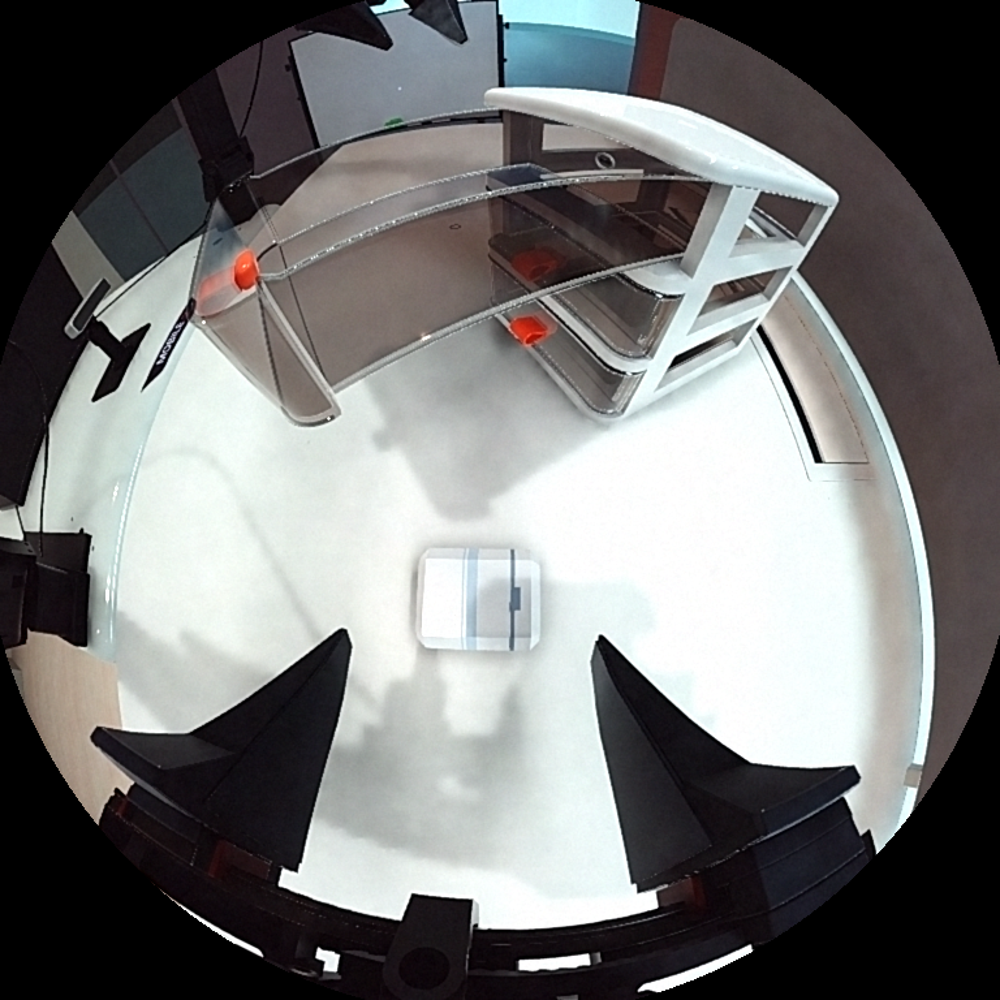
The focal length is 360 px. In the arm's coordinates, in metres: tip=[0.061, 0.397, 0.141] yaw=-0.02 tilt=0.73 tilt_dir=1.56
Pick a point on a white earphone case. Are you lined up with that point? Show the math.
White earphone case: at (453, 597)
Where the gripper would land if lowered vertically: (479, 644)
Gap right in the picture ≈ -0.010 m
Gap up in the picture ≈ 0.021 m
Picture right, in the arm's axes = (cos(yaw), sin(yaw)) = (cos(-0.02), sin(-0.02)) = (1.000, -0.020)
Picture up, in the arm's axes = (-sin(yaw), cos(yaw)) = (0.020, 1.000)
Move = gap right × picture right + gap up × picture up = -0.010 × (1.000, -0.020) + 0.021 × (0.020, 1.000) = (-0.010, 0.021) m
Target = tip + move = (0.061, 0.397) + (-0.010, 0.021) = (0.051, 0.418) m
Length of the move = √((-0.010)² + 0.021²) = 0.023 m
Lined up (within 0.02 m)? 0.023 ≥ 0.02, so no
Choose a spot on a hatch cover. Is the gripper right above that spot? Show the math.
Hatch cover: at (830, 412)
Where the gripper would land if lowered vertically: (479, 644)
Gap right in the picture ≈ 0.292 m
Gap up in the picture ≈ 0.153 m
Picture right, in the arm's axes = (cos(yaw), sin(yaw)) = (cos(-0.02), sin(-0.02)) = (1.000, -0.020)
Picture up, in the arm's axes = (-sin(yaw), cos(yaw)) = (0.020, 1.000)
Move = gap right × picture right + gap up × picture up = 0.292 × (1.000, -0.020) + 0.153 × (0.020, 1.000) = (0.295, 0.147) m
Target = tip + move = (0.061, 0.397) + (0.295, 0.147) = (0.356, 0.544) m
Length of the move = √(0.295² + 0.147²) = 0.330 m
Lined up (within 0.02 m)? 0.330 ≥ 0.02, so no
